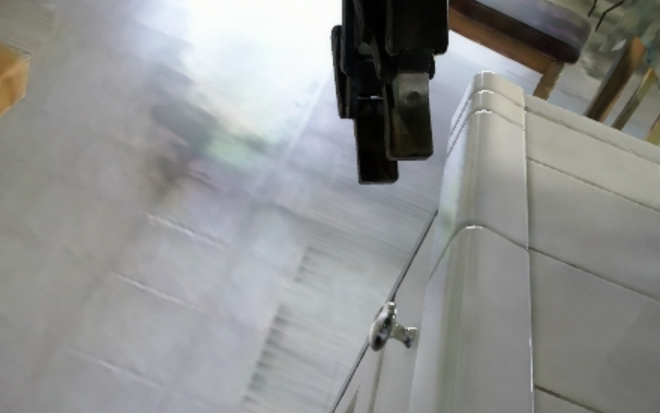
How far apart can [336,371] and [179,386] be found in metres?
0.333

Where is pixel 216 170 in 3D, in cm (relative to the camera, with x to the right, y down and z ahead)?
(-28.6, -9.1, 210.9)

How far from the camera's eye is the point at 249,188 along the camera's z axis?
6.875 feet

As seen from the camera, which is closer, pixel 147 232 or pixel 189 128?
pixel 147 232

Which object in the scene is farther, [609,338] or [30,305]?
[30,305]

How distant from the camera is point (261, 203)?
2.061 metres

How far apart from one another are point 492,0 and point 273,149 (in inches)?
28.21

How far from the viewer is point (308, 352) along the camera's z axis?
170.0cm

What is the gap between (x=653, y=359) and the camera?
0.430m

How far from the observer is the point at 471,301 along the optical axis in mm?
409

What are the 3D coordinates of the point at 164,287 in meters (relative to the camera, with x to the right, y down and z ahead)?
(-0.338, 0.165, 1.703)

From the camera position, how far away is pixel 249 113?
2.401 meters

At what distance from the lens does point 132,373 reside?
149.9 centimetres

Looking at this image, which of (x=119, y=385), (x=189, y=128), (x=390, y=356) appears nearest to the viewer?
(x=390, y=356)

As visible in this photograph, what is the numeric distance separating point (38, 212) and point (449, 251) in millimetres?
1452

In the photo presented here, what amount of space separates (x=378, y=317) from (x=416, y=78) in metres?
0.221

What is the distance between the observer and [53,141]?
6.451ft
